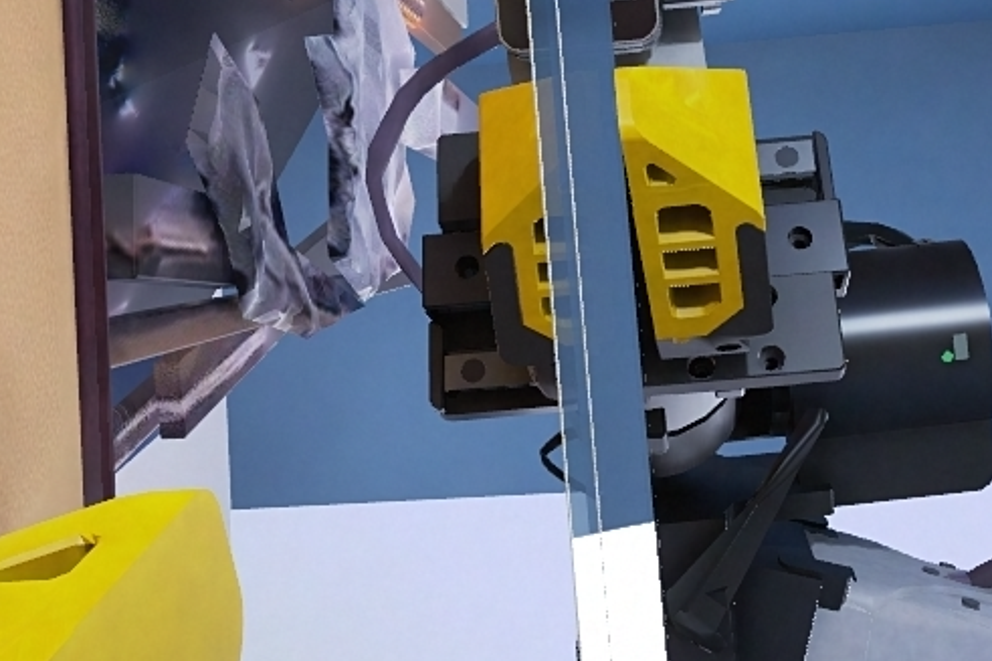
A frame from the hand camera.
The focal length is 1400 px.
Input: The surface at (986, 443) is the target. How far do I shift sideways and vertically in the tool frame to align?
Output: Right 10.7 centimeters; down 20.7 centimeters.
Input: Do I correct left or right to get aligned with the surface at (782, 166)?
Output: Right.
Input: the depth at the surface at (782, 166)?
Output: 35.0 centimeters.
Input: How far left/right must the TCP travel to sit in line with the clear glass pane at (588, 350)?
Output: Left 0.4 centimeters.
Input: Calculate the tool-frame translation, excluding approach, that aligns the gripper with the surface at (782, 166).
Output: Right 4.2 centimeters; down 10.8 centimeters.
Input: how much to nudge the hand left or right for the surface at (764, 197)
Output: Right 3.8 centimeters.
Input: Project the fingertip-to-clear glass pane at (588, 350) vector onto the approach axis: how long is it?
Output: 2.2 centimeters.
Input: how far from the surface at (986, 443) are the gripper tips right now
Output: 33.1 centimeters.
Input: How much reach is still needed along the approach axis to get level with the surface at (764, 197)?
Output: 22.8 centimeters.
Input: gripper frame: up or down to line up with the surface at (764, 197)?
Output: Down.
